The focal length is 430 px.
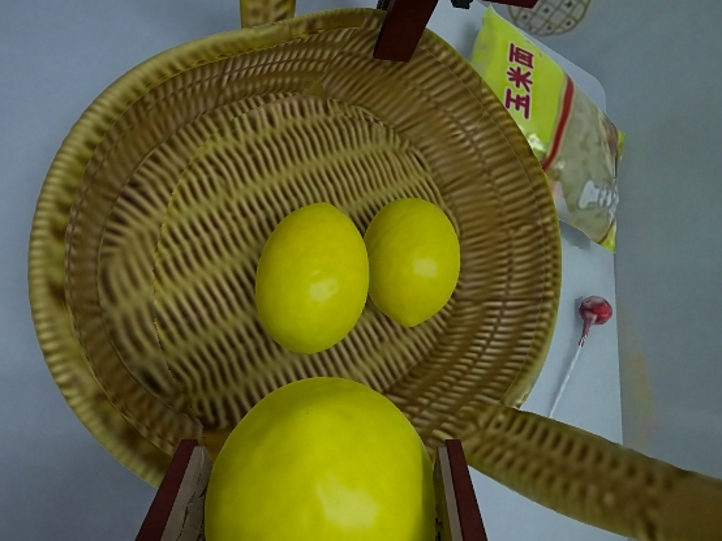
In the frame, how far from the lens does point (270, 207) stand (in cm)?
25.4

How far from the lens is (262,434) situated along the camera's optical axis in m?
0.09

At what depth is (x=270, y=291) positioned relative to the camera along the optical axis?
0.20 m

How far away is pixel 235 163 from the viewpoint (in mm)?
249

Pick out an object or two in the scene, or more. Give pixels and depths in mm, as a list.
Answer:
- red lollipop [596, 308]: 362 mm
- yellow lemon [305, 244]: 203 mm

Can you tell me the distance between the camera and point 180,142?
236 mm

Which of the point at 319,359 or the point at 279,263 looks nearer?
the point at 279,263

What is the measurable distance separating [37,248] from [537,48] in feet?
1.22

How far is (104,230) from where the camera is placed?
8.33 inches

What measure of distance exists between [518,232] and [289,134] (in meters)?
0.17

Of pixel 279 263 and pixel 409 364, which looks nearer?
pixel 279 263

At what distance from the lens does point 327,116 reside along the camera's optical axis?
284mm

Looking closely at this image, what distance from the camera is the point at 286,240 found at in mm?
207

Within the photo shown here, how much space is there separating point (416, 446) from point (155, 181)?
19.5cm

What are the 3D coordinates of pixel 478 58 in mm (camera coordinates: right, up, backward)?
(95, 170, -336)

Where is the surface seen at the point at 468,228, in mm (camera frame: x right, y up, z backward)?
(79, 31, -314)

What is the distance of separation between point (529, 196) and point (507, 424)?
15.6 centimetres

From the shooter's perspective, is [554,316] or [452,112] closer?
[554,316]
